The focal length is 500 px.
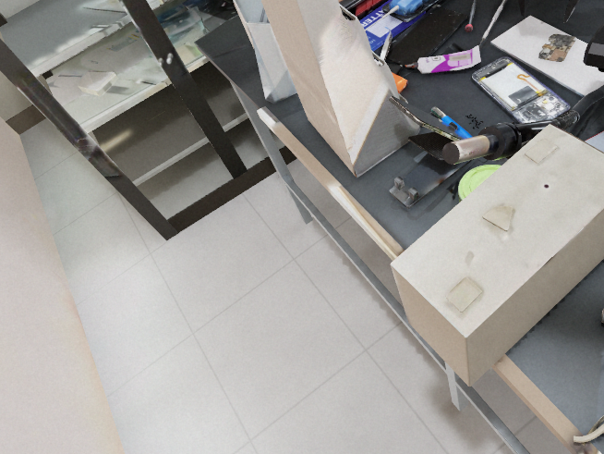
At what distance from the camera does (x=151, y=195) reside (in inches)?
75.42

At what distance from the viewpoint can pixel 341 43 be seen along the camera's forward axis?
25.25 inches

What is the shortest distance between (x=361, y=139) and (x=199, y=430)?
1.053 meters

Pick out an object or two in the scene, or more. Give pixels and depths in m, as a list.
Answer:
- circuit board (563, 46): 0.835 m
- organizer (355, 120): 0.737 m
- black hose (581, 105): 0.686 m
- beige box (464, 267): 0.493 m

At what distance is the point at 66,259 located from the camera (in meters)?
1.976

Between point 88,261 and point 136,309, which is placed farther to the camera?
point 88,261

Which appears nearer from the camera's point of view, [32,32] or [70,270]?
[32,32]

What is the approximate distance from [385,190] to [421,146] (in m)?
0.093

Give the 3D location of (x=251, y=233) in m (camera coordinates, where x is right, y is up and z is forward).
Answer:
(-0.177, -0.023, 1.777)

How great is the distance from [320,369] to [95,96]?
107.9 centimetres

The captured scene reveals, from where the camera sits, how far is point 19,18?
1.557 metres

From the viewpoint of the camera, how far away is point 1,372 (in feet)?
3.928

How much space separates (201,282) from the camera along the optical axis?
1.724m

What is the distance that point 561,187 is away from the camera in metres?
0.507

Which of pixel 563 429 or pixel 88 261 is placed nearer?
pixel 563 429

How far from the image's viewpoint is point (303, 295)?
157.9 cm

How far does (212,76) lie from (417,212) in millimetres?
1365

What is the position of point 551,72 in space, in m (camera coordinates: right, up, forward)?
(0.415, 0.256, 0.815)
